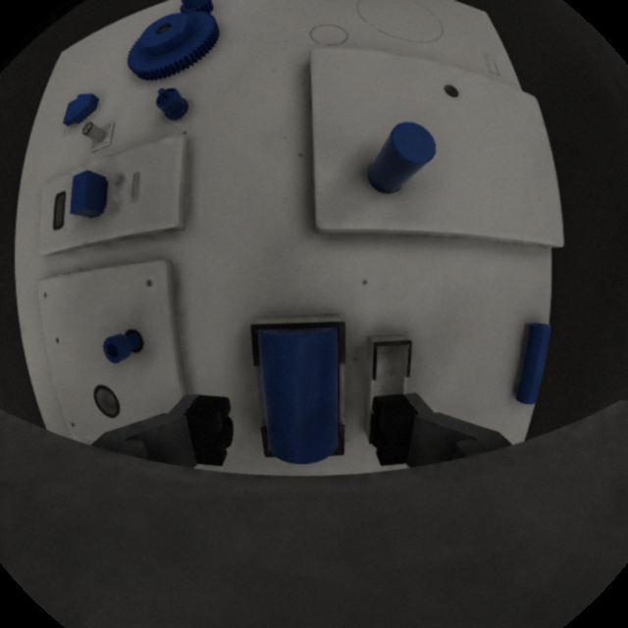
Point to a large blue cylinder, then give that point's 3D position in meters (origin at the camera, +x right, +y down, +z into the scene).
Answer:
[303,366], at (-0.004, 0.019, 0.100)

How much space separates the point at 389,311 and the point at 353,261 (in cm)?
3.0

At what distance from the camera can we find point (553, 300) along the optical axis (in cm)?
14.0

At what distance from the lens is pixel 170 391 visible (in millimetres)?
126

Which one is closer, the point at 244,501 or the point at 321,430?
the point at 244,501

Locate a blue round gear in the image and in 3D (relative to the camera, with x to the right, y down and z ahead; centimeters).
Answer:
(194, 33), at (-7.2, -17.0, 9.4)

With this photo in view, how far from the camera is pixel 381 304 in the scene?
0.131m

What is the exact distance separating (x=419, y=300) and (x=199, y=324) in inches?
4.36

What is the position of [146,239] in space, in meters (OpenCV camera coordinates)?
(-0.088, -0.039, 0.123)

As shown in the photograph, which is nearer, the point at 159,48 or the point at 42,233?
the point at 159,48

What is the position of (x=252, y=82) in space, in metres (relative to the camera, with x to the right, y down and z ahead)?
(-0.034, -0.126, 0.111)

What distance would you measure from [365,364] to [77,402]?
0.184 metres

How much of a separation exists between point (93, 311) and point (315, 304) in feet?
0.403

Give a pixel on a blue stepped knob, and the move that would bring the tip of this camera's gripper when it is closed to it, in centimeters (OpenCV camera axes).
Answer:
(173,98), offset (-6.8, -14.6, 1.0)

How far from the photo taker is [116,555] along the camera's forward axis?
0.054 feet

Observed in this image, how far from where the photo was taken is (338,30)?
0.345ft

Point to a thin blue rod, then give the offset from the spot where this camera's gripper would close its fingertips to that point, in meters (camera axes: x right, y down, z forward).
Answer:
(529, 375), offset (0.134, 0.003, 0.039)

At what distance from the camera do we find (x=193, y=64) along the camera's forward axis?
0.107 metres

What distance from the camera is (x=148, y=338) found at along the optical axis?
0.399 ft

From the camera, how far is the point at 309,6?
100mm

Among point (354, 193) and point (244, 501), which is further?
point (354, 193)

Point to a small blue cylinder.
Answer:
(121, 344)
